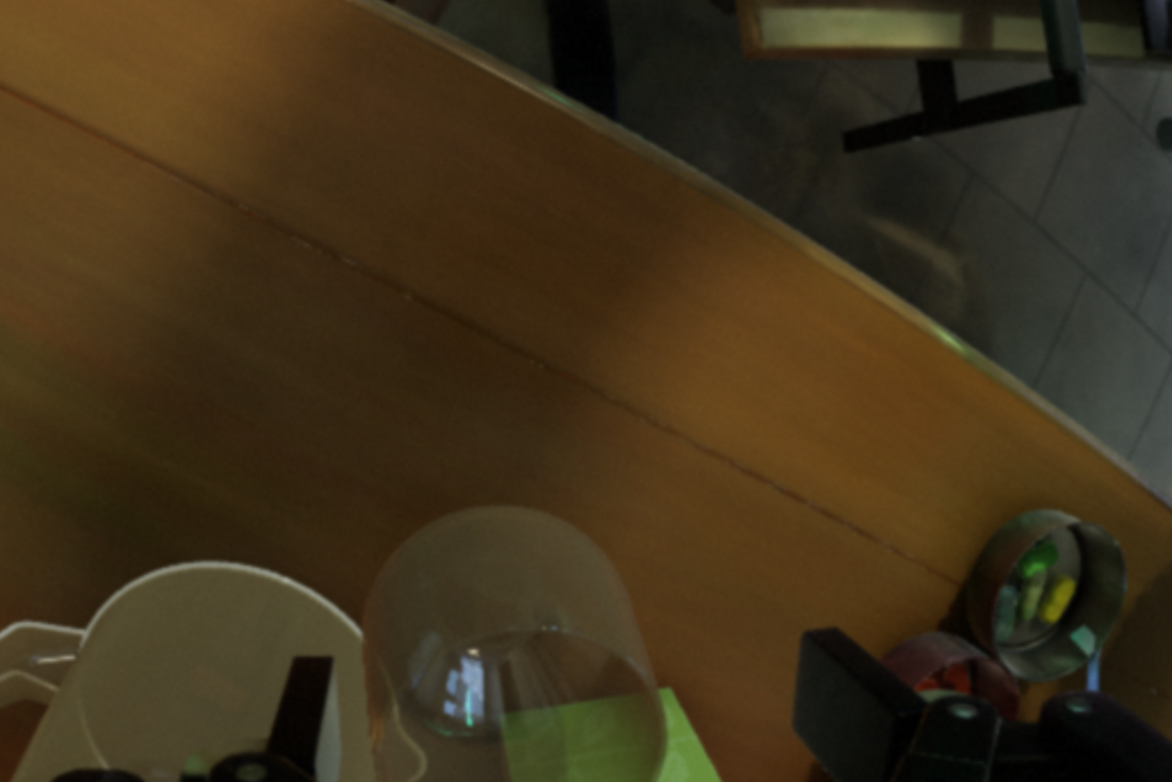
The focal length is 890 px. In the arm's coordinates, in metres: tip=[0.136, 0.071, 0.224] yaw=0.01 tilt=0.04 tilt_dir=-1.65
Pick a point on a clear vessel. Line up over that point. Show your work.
Clear vessel: pixel (523, 607)
Spot straight below the gripper: (497, 475)
Error right in the picture ≈ -0.003 m
Error up in the picture ≈ -0.006 m
Picture right, in the arm's axes = (cos(yaw), sin(yaw)) = (cos(0.01), sin(0.01)) = (1.000, 0.010)
Picture up, in the arm's axes = (-sin(yaw), cos(yaw)) = (-0.010, 1.000)
Move = error right × picture right + error up × picture up = -0.003 × (1.000, 0.010) + (-0.006) × (-0.010, 1.000) = (-0.003, -0.006) m
Goal = tip + move = (0.136, 0.071) + (-0.003, -0.006) = (0.133, 0.065) m
Distance to move = √((-0.003)² + (-0.006)²) = 0.007 m
Lined up before moving (within 0.02 m)? 0.007 < 0.02, so yes
